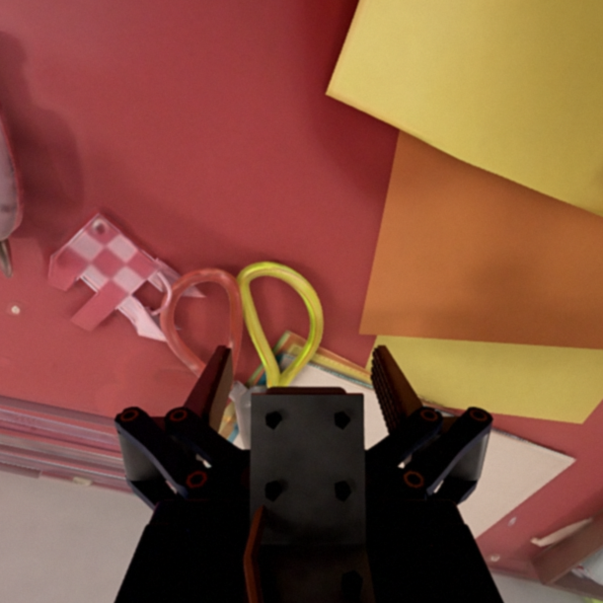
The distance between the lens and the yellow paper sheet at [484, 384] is 29.9 cm.
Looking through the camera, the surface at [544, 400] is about 31.2 cm away.
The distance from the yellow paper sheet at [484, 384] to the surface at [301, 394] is 26.2 cm.
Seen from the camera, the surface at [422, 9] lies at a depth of 16.4 cm.
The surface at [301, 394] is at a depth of 8.8 cm.
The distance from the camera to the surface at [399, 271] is 24.2 cm.
